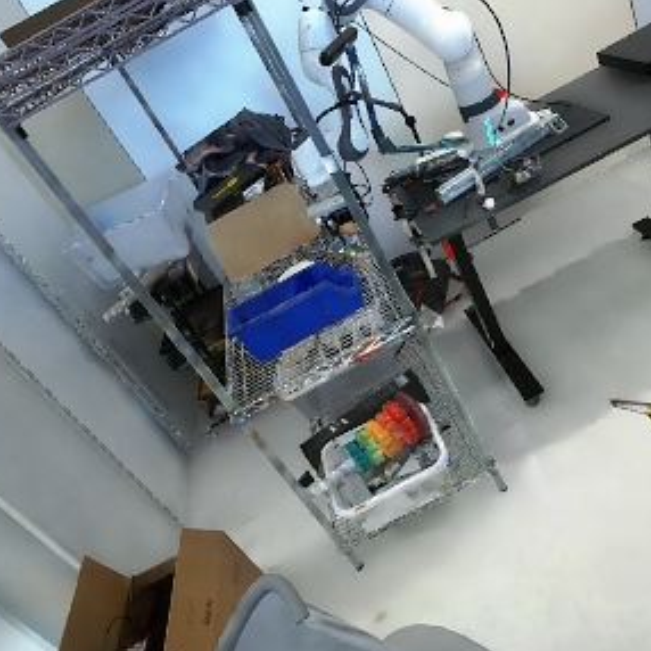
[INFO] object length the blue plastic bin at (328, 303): 0.4 m
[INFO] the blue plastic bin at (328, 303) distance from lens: 1.6 m
